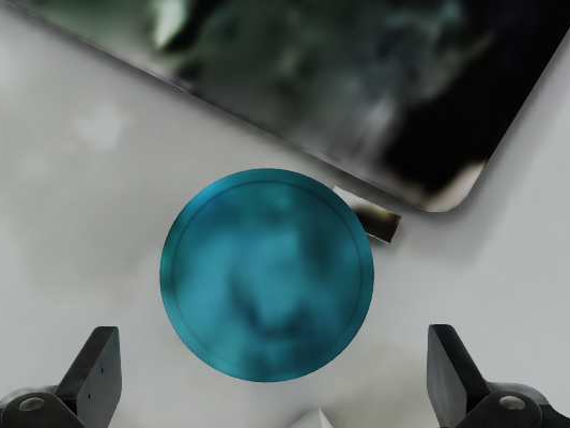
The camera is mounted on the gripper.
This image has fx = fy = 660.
Input: Estimate depth: the spot at (x=465, y=226). Give it in m. Return JSON.
Output: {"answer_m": 0.297}
Input: what is distance of the spot at (x=329, y=131) to the camera
Give it in m. Return JSON.
Output: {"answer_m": 0.288}
Input: the depth at the spot at (x=3, y=288) in m? Return JSON.
Output: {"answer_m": 0.294}
Input: Along the viewing direction, how far away is the spot at (x=305, y=26) in m? Return JSON.
Output: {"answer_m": 0.288}
